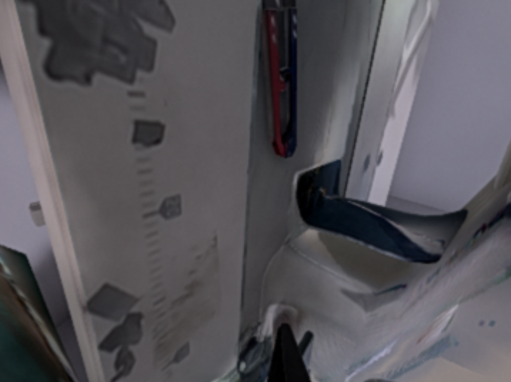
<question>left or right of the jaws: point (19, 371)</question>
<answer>left</answer>
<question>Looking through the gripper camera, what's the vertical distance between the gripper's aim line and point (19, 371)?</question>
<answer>down 5.6 centimeters</answer>
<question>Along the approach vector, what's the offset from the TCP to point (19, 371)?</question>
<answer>about 1.4 centimeters</answer>
